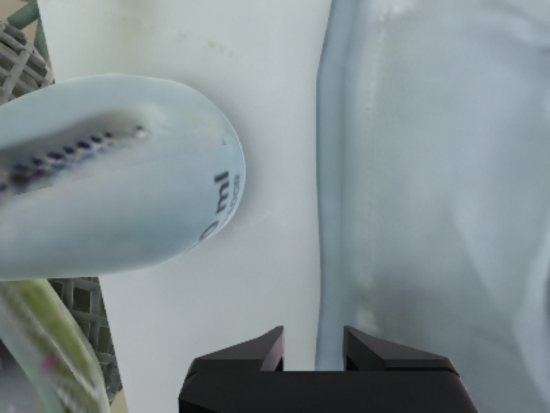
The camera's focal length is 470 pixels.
Question: distance the spray bottle at <39, 150> and pixel <345, 296>
Measure in cm. Answer in JSON.
Answer: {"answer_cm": 14.1}

Question: I'm wondering how far pixel <549, 76> is from pixel <13, 228>. Measure in cm. Answer in JSON.
Answer: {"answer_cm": 16.4}

Question: How far is pixel <344, 131> from pixel <508, 3>? Measure in cm. Answer in JSON.
Answer: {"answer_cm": 7.4}

Question: Need to know the nearer one: the spray bottle at <39, 150> or pixel <345, 296>. Answer in JSON.
Answer: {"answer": "spray bottle at <39, 150>"}

Question: For this photo, is pixel <486, 251> or pixel <13, 228> closer to the camera? Answer in JSON.
Answer: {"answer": "pixel <13, 228>"}

